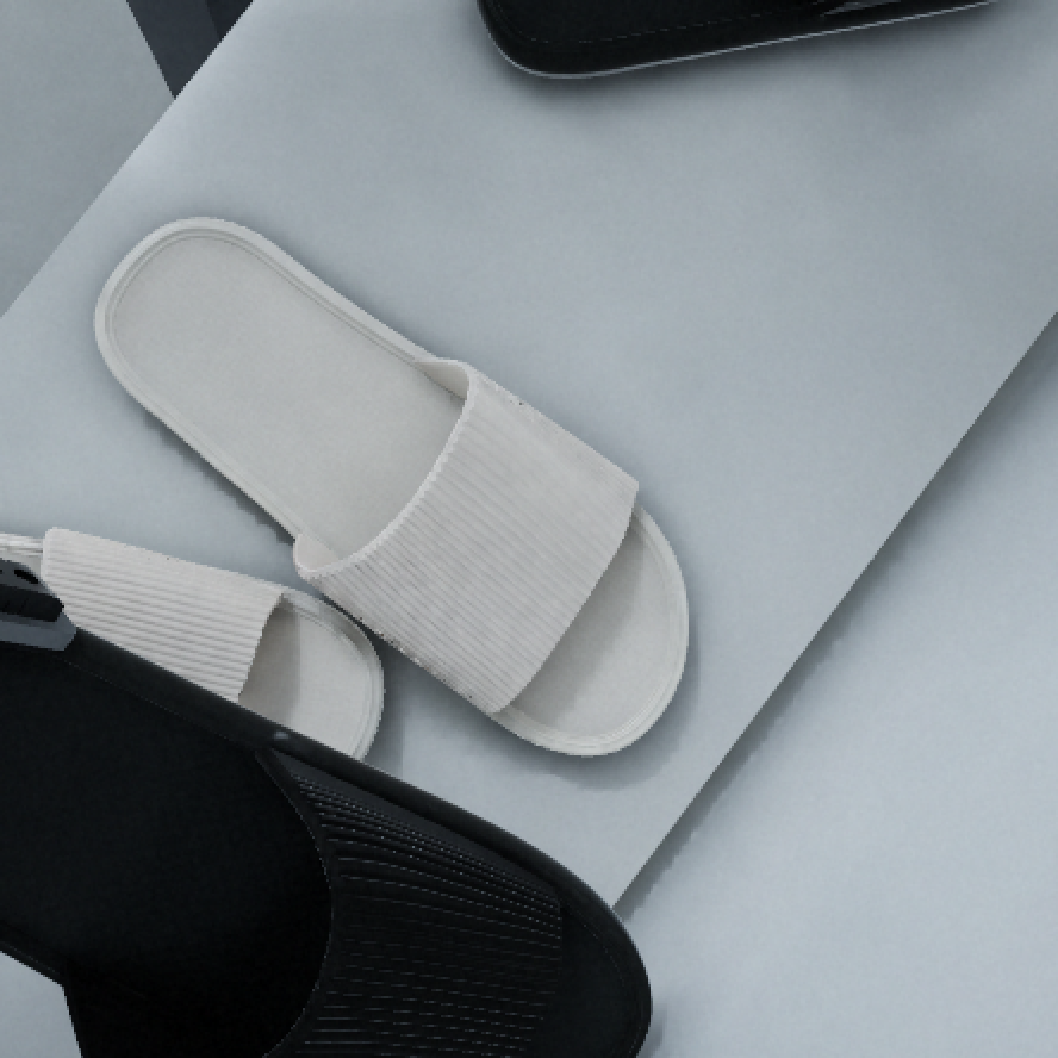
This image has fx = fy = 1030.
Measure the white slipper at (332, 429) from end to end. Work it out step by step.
True size: about 25.2 cm
Endpoints: (114, 270), (678, 683)
Size in pixels = sqrt((678 - 114)^2 + (683 - 270)^2) = 699 px
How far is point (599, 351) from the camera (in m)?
0.393
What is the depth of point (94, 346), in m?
0.394
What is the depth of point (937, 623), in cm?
33.1
